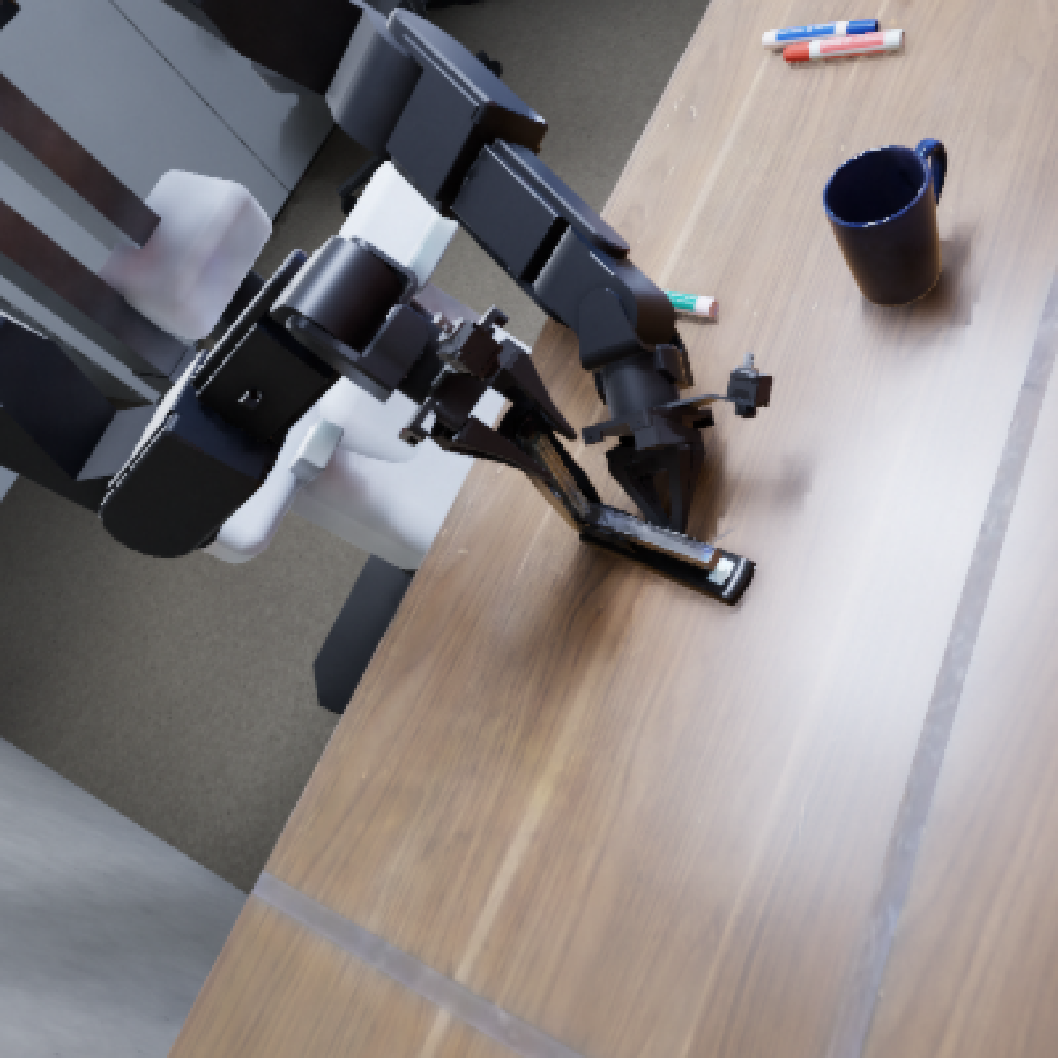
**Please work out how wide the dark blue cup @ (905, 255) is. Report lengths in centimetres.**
8.4 centimetres

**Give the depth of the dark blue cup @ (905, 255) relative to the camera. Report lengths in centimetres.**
72.6 centimetres

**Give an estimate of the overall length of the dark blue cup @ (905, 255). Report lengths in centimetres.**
12.1 centimetres

